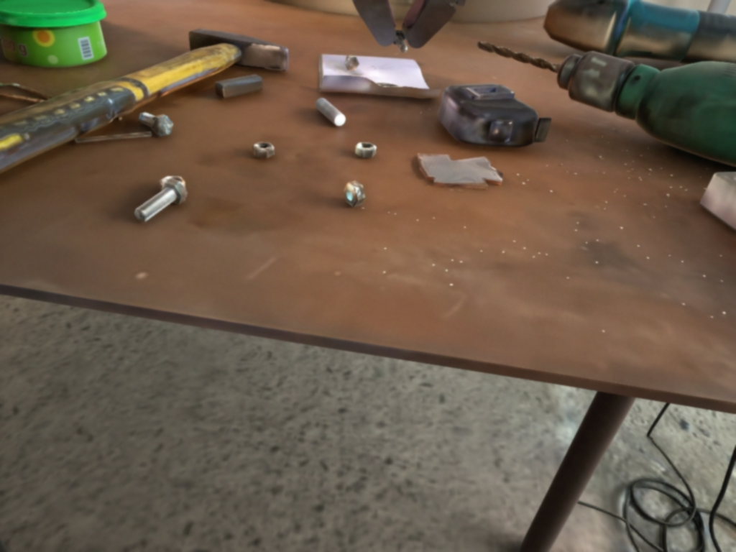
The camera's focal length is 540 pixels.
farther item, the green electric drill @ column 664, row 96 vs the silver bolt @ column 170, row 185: The green electric drill
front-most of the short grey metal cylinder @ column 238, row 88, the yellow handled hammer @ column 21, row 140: The yellow handled hammer
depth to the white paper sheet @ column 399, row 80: 0.534 meters
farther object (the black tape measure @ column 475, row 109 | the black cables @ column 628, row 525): The black cables
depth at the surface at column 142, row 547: 0.853 meters
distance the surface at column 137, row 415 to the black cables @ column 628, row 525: 0.923 meters
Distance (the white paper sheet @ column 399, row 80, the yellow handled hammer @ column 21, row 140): 0.336 meters
